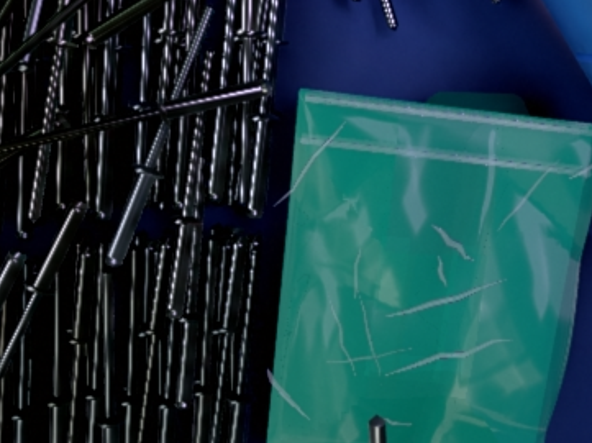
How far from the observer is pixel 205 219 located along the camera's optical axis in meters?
0.168

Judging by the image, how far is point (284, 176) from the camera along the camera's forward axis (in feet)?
0.543

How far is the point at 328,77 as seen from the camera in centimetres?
16.1

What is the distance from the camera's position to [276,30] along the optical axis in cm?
15.1

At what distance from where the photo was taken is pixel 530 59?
0.158 metres

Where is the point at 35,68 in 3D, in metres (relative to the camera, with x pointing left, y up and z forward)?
(0.045, 0.026, 0.157)

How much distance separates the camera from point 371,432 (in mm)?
90

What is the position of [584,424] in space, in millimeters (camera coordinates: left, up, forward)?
(-61, -43, 174)

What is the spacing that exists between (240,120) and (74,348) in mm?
53

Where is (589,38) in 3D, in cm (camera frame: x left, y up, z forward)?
(-4.9, 3.1, 14.1)

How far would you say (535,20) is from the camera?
0.156 metres

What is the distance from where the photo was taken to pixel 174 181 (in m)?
0.157

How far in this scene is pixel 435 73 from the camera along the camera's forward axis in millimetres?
160
